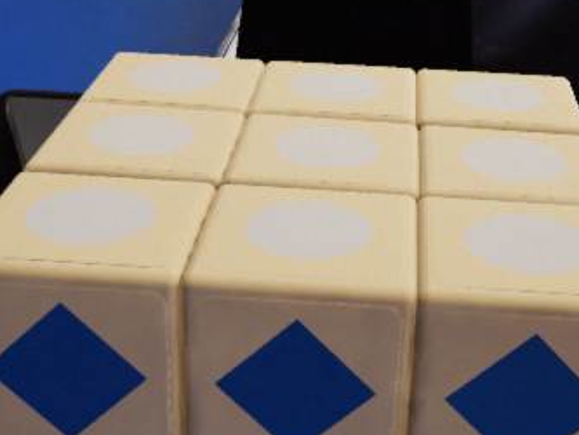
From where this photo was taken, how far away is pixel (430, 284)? Looks like 8.9cm.
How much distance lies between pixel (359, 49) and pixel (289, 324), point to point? Just about 14.2cm.
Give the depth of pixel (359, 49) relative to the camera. Roughly 22.4cm.
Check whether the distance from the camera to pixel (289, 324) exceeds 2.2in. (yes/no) yes
